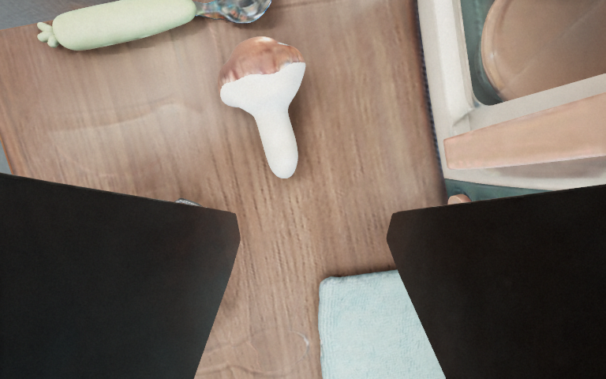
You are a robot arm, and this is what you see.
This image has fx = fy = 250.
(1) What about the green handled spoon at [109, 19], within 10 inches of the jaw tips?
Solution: Yes.
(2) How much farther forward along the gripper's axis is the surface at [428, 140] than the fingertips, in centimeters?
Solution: 11.3 centimeters.
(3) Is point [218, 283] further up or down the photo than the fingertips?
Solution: Down.
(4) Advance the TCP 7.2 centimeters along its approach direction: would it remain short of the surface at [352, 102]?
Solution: Yes.
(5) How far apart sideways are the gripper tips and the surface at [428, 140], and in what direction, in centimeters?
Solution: Right 8.9 centimeters.
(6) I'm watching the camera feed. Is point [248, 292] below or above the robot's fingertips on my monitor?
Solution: Below.
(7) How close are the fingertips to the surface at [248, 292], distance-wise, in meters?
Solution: 0.135 meters.
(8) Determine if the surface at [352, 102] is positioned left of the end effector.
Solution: No.
